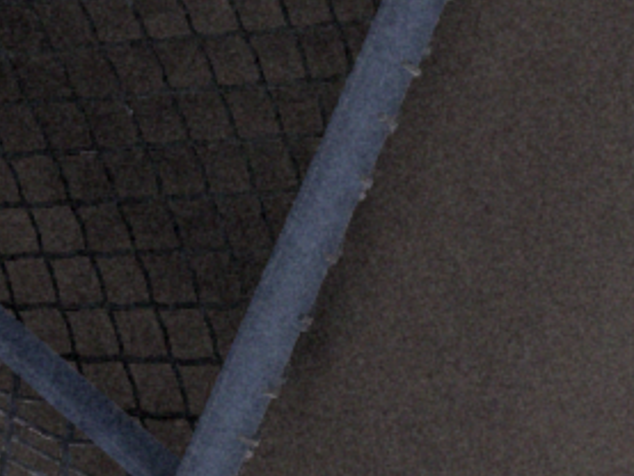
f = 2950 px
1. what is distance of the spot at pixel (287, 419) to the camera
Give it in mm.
459 mm
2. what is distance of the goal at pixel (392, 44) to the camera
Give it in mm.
394 mm
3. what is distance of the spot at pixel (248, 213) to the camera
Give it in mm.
471 mm
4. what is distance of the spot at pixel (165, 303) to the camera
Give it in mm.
474 mm
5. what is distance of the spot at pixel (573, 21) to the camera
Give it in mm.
423 mm
